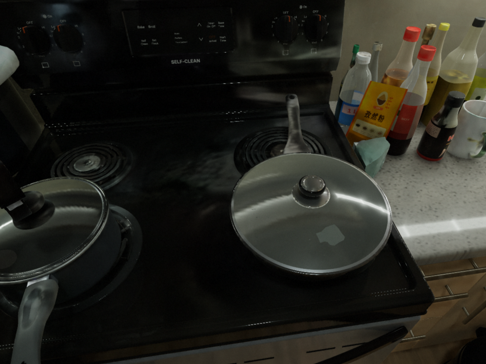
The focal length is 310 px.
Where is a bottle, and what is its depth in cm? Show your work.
Location: (410, 101)
Edges: (396, 155), (425, 44)
Size in pixels = sqrt((425 - 396)^2 + (155 - 44)^2) = 115 px
Real size: about 26.7 cm
Distance from the camera = focal length * real size / size in pixels = 310 * 26.7 / 115 = 72.0 cm
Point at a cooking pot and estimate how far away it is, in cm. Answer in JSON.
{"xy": [55, 281], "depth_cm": 41.0}
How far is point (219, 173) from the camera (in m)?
0.693
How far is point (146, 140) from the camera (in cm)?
77.7
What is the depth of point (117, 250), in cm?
51.4
